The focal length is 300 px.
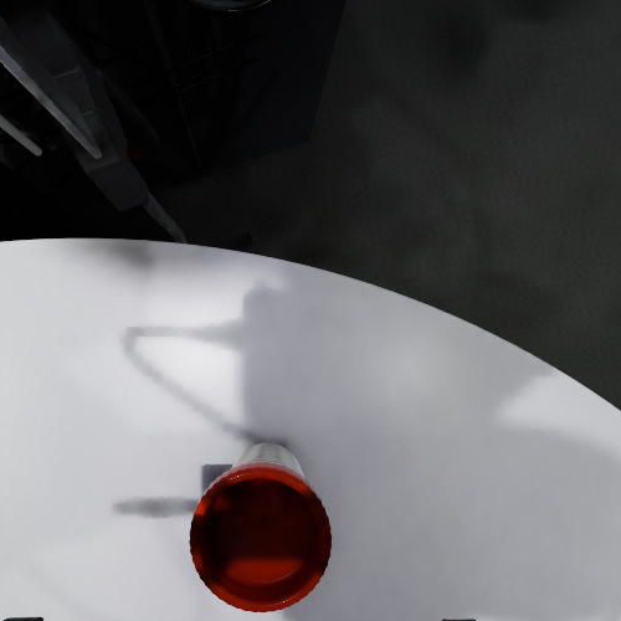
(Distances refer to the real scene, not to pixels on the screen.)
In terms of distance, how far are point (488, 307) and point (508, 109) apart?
574 millimetres

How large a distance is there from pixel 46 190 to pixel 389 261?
1.03m

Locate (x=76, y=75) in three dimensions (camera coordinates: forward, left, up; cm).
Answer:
(15.6, 11.8, 11.0)

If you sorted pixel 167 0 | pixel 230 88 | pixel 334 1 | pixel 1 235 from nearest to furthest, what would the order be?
1. pixel 1 235
2. pixel 167 0
3. pixel 334 1
4. pixel 230 88

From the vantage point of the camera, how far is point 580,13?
1119 millimetres

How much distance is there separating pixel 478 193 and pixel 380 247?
327mm

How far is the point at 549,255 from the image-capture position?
39.53 inches

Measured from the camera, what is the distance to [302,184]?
952mm

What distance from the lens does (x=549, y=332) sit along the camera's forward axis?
97.0 centimetres

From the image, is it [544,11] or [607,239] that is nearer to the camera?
[607,239]

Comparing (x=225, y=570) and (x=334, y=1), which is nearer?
(x=225, y=570)

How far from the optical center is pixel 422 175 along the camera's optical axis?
1.00 meters

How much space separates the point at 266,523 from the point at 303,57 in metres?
0.83

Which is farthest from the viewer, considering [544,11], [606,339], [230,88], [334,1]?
[544,11]

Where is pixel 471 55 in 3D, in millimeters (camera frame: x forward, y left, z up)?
(1065, -436, 699)

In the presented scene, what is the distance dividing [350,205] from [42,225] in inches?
30.10

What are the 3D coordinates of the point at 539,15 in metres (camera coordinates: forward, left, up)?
(1.105, -0.629, 0.807)

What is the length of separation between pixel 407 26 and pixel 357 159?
1.328 feet

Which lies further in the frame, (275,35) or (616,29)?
(616,29)

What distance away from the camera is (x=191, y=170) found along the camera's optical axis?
3.020ft

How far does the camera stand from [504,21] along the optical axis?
1090mm

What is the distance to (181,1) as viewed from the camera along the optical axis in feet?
1.66

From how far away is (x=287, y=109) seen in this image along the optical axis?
2.675ft
